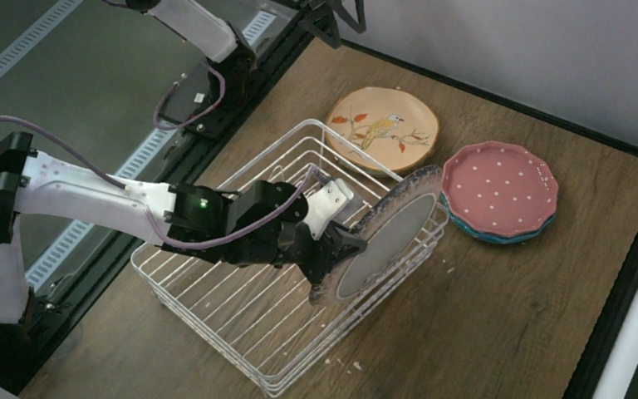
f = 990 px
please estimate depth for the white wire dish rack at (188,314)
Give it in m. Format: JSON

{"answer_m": 1.42}

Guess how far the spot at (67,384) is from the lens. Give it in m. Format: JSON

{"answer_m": 1.48}

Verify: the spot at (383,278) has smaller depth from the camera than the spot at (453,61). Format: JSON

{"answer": true}

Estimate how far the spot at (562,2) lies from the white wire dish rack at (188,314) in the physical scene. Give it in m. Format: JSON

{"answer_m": 0.83}

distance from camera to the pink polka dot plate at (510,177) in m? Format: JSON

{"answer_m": 1.70}

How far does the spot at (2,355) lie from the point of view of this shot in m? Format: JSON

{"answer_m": 1.44}

